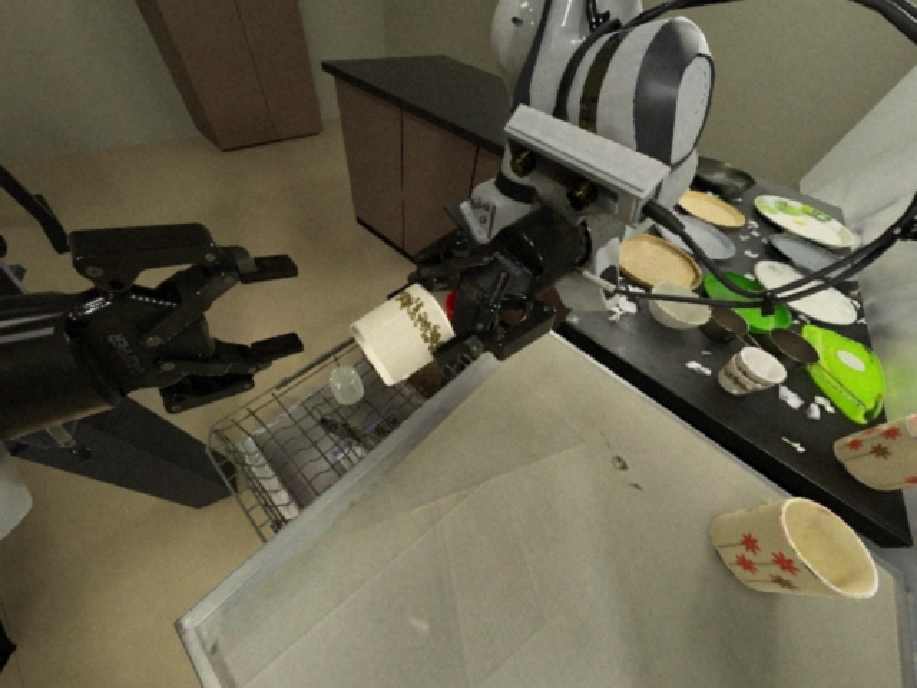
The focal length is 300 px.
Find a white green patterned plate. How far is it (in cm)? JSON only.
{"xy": [774, 209], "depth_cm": 104.9}
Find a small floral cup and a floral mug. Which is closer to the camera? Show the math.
Small floral cup: pixel (410, 340), depth: about 23.2 cm
Floral mug: pixel (775, 561), depth: about 30.5 cm
Compare the depths: 23.2 < 30.5
Closer to the camera: small floral cup
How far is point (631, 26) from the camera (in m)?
0.25
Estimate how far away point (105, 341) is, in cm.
17.5
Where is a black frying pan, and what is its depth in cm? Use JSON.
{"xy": [732, 177], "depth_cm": 113.0}
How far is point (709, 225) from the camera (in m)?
0.88
